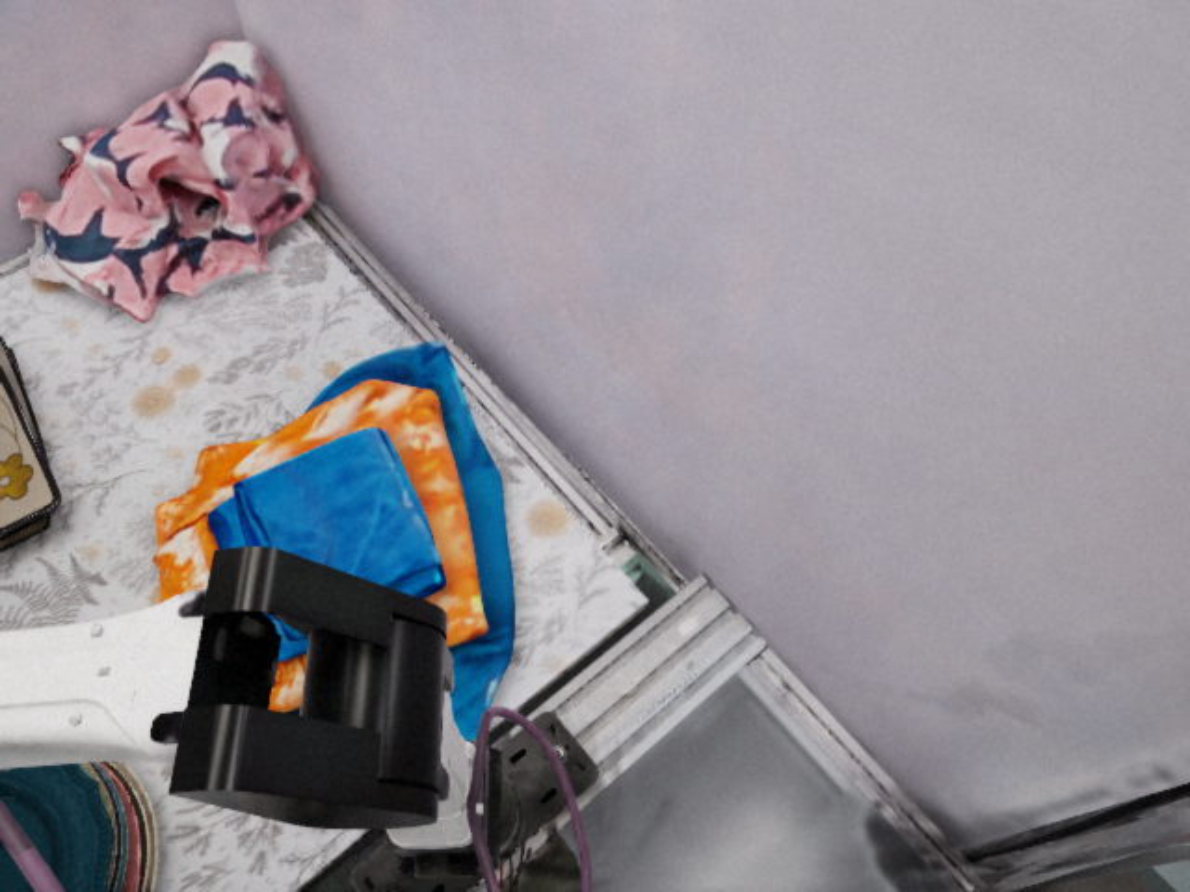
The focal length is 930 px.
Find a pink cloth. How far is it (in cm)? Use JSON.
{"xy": [224, 142], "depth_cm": 93.3}
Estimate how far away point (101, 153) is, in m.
0.930
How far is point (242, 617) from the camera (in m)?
0.370
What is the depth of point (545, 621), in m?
0.842
